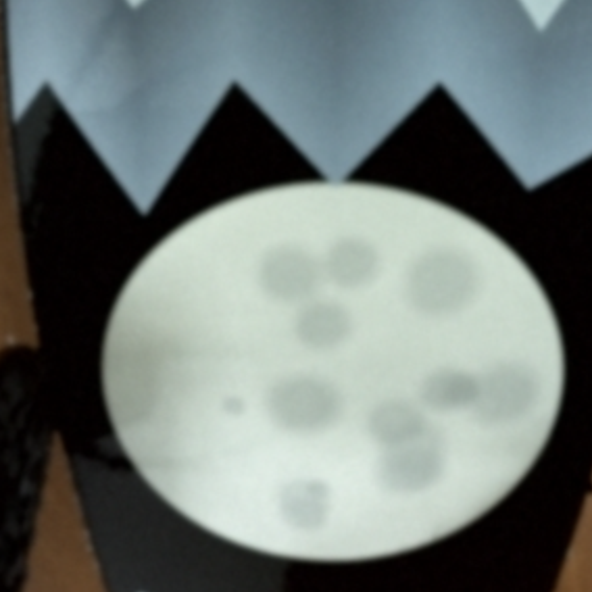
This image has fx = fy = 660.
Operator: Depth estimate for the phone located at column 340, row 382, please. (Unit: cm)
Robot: 8
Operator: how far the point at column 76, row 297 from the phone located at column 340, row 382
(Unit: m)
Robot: 0.03
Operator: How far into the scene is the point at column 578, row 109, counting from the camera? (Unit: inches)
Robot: 2
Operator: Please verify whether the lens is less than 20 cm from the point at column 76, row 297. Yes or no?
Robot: yes
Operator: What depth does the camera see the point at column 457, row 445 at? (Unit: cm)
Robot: 8
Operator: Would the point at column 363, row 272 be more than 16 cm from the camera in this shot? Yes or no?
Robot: no
